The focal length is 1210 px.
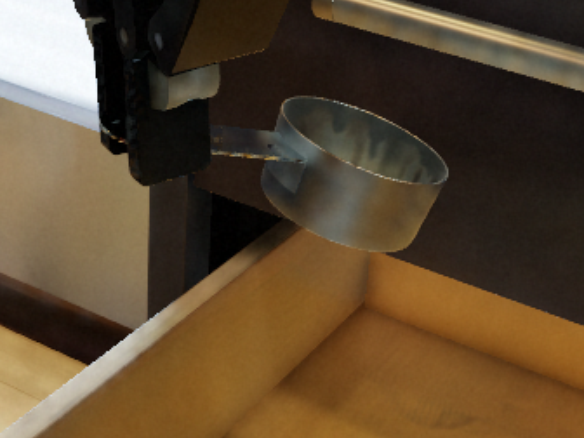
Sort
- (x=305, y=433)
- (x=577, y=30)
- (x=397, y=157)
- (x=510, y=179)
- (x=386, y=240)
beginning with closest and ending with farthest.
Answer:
(x=386, y=240) → (x=397, y=157) → (x=577, y=30) → (x=510, y=179) → (x=305, y=433)

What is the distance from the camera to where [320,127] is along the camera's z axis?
1.310 ft

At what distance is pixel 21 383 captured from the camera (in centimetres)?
157.8

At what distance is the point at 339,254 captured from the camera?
0.637 meters

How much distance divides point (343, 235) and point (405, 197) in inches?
0.86

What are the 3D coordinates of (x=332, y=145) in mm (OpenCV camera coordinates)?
(14, -25, 403)

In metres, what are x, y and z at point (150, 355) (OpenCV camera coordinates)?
(-0.057, 0.055, 0.491)

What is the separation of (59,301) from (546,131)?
135.3 centimetres

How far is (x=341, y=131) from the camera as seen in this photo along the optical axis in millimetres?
402

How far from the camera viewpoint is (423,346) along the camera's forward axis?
0.657m

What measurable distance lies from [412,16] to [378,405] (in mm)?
251

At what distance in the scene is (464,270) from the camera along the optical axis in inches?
19.32

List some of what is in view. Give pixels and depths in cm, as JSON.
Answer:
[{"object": "measuring cup", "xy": [329, 145], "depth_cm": 40.3}]

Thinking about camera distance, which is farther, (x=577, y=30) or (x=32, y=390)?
(x=32, y=390)

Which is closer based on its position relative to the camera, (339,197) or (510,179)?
(339,197)

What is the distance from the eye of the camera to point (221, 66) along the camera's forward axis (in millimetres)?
515

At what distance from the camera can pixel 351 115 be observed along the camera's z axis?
401 mm

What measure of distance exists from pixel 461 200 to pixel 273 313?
142mm
